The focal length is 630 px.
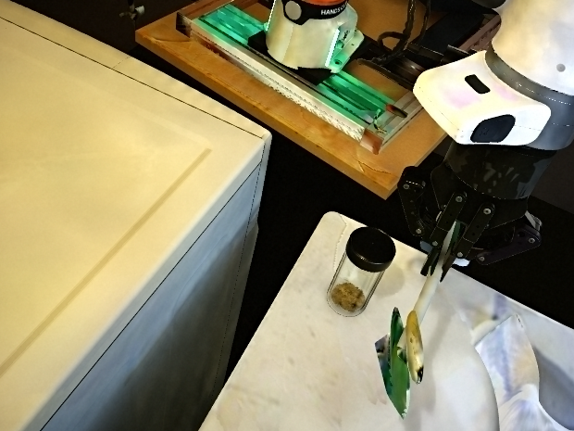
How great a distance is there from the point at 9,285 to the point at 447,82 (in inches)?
16.22

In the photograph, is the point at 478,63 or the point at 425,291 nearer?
the point at 478,63

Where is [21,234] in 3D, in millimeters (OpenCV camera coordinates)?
(-255, 18, 602)

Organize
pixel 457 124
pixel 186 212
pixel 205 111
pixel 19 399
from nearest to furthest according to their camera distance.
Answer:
pixel 457 124
pixel 19 399
pixel 186 212
pixel 205 111

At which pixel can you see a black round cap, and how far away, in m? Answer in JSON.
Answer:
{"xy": [370, 253], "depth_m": 0.634}

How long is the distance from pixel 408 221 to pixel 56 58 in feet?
1.643

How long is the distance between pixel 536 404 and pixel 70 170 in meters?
0.547

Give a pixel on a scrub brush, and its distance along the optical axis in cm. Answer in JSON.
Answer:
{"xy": [393, 374], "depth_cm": 54.0}

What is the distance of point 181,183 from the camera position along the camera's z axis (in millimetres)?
683

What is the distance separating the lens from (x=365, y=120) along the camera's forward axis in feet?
3.821

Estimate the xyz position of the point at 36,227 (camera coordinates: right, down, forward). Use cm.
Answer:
(-24.4, 1.2, 61.0)

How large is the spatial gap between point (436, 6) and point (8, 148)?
1094mm

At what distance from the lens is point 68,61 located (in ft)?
2.592

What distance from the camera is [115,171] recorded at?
2.229 feet

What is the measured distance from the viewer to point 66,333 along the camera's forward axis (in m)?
0.538

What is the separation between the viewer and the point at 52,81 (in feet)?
2.500

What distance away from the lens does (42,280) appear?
57.2 centimetres

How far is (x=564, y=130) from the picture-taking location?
0.446 meters

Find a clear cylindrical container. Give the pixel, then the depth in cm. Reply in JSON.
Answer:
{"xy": [351, 289], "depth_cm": 66.6}

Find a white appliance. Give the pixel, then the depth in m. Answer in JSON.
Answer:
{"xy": [136, 69], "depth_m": 0.804}

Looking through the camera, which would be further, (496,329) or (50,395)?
(496,329)

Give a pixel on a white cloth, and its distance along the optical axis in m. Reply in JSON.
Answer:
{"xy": [505, 360], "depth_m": 0.704}
